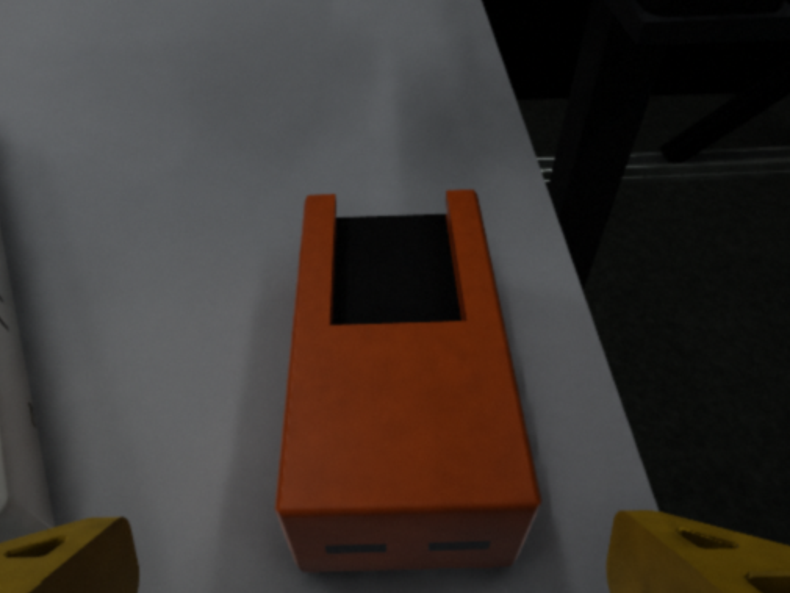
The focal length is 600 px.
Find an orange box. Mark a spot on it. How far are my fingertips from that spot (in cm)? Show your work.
Where the fingertips would meet: at (372, 543), depth ≈ 9.1 cm
Orange box: at (369, 355), depth ≈ 13.8 cm
Forward = object depth − fingertip depth = 13.8 − 9.1 = 4.7 cm
Right of the fingertips ≈ -0.1 cm
Down from the fingertips ≈ -2.3 cm
Total distance = √(forward² + right² + down²) = √(4.7² + (-0.1)² + (-2.3)²) = 5.2 cm
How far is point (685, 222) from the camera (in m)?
1.13
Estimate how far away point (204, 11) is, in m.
0.36
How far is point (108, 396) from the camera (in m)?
0.17
